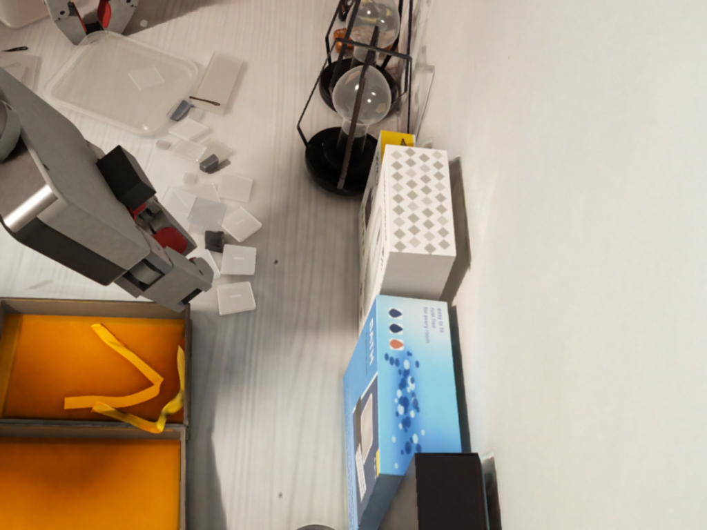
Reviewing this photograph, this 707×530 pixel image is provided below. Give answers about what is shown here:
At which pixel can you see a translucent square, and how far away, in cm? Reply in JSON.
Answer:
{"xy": [217, 210], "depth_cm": 88.6}

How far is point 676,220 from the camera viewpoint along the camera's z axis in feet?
1.220

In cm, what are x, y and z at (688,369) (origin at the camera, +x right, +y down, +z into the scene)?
(13.8, 4.3, 35.0)

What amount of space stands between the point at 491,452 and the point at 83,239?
31.1 centimetres

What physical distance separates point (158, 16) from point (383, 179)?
0.505 metres

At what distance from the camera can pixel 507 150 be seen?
0.616 metres

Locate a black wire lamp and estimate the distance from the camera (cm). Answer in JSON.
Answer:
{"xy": [369, 98], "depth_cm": 86.4}

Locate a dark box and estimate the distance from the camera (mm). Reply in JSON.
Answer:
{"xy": [403, 498], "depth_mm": 585}

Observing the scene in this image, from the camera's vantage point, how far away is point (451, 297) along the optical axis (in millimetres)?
733

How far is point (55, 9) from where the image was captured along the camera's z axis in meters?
0.955

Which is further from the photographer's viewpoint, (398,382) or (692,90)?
(398,382)

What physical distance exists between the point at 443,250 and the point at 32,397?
37.9 centimetres

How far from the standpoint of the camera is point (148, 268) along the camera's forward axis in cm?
62.8

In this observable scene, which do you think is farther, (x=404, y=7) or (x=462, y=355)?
(x=404, y=7)

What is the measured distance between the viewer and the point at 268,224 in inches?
35.70

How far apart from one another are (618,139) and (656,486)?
17.7cm

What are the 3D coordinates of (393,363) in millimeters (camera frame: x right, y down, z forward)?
(32, 77, 661)

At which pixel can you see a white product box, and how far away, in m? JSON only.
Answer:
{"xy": [420, 234], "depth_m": 0.673}

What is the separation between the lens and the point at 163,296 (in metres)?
0.672

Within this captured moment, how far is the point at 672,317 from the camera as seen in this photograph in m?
0.367

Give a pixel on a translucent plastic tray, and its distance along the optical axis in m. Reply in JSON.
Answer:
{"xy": [112, 100], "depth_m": 0.972}

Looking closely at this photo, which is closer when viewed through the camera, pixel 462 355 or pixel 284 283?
pixel 462 355
